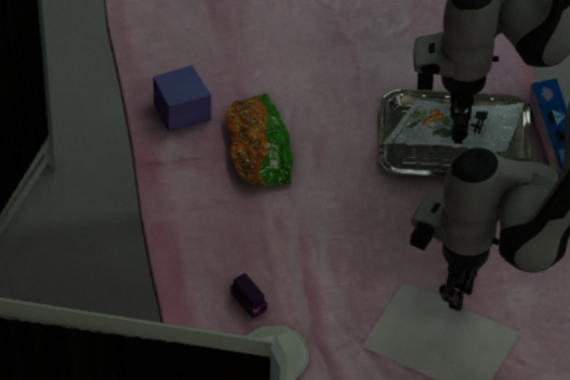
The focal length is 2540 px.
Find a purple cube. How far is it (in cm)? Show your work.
Pixel: (191, 106)
Endpoints: (174, 70), (190, 126)
Size in the image = √((190 − 174)² + (126 − 70)²) = 58 px
Physical size ≈ 10.1 cm
Depth = focal length × physical size / size in the image = 2540 × 10.1 / 58 = 442.3 cm
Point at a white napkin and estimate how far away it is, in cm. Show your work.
Pixel: (448, 342)
Endpoints: (383, 313), (499, 366)
Size in the image = √((499 − 383)² + (366 − 313)²) = 128 px
Physical size ≈ 21.0 cm
Depth = focal length × physical size / size in the image = 2540 × 21.0 / 128 = 416.7 cm
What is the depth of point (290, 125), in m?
4.406
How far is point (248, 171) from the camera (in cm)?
430.7
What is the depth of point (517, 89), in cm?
445.6
